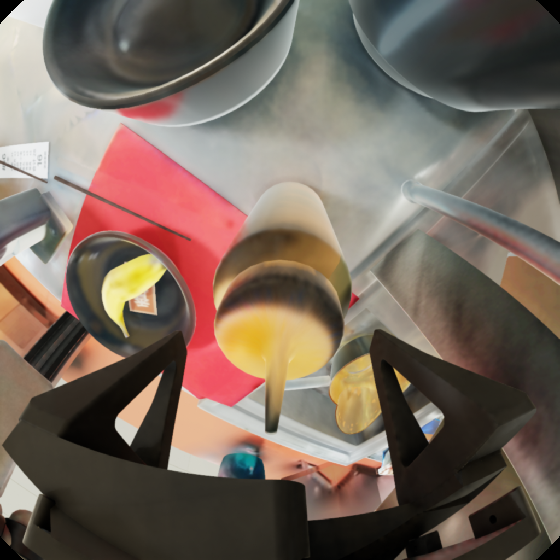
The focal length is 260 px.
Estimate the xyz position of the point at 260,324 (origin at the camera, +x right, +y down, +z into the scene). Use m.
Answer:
(-0.008, 0.018, 0.107)

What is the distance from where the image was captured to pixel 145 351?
0.274 ft

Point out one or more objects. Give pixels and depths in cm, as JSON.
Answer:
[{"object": "thin dark chopstick", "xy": [119, 207], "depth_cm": 28.9}, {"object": "yellow banana", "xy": [129, 285], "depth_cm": 30.0}, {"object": "white paper order slip", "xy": [25, 157], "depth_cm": 23.9}]

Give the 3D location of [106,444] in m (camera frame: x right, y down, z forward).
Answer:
(-0.047, 0.044, 0.050)

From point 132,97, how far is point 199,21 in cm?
9.8

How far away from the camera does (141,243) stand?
0.843ft

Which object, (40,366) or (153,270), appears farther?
(40,366)

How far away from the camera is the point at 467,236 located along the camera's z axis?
12.76 inches

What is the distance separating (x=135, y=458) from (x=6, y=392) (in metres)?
0.51

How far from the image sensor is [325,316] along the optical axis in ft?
0.36

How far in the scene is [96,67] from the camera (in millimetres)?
127

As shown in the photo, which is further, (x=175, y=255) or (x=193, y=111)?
(x=175, y=255)

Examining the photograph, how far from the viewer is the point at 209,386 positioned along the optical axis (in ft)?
1.42

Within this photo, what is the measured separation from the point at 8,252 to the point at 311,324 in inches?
16.14

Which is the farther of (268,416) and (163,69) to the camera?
(163,69)

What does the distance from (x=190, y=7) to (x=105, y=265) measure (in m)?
0.34

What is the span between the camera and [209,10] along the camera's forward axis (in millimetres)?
122

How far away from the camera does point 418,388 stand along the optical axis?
2.88 inches
